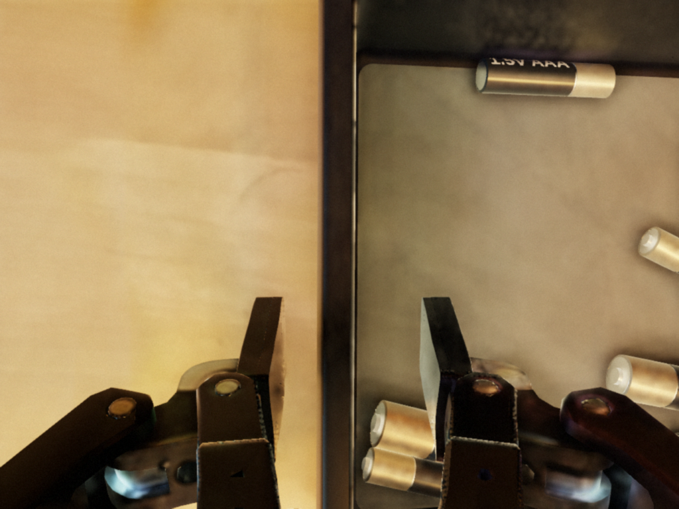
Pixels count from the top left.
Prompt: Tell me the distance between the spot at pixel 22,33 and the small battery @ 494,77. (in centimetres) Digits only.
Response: 13.6

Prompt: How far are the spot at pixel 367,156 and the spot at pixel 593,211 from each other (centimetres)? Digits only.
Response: 7.6

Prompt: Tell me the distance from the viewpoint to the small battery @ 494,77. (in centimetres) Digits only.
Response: 21.5

